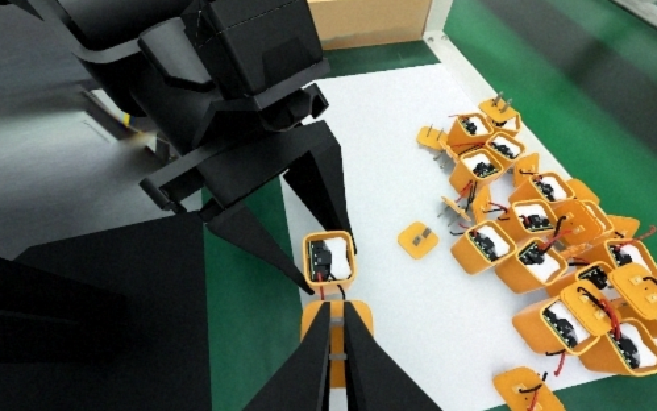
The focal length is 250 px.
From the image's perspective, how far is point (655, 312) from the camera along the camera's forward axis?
150 millimetres

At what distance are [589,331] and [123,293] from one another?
3.059 feet

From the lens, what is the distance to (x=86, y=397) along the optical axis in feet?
1.886

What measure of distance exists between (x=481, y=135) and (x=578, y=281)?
15.6 cm

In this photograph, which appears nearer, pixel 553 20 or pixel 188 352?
pixel 553 20

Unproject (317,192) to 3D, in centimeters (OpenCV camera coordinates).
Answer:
(-0.7, -0.8, 19.0)

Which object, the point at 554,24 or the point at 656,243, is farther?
the point at 554,24

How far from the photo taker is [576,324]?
0.543 ft

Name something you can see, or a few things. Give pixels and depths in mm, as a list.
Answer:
- orange plug adapter (486, 235): 204 mm
- open cardboard packing box (342, 27): 388 mm

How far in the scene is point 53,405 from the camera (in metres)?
0.568

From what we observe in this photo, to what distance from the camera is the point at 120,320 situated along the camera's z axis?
665mm

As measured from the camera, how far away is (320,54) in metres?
0.072

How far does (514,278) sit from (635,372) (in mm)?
85

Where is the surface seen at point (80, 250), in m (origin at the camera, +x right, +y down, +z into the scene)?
(-0.730, 0.141, 0.773)

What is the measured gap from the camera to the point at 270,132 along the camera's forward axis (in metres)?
0.134

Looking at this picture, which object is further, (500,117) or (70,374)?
(70,374)

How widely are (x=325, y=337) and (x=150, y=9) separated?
0.523ft

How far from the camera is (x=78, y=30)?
123mm
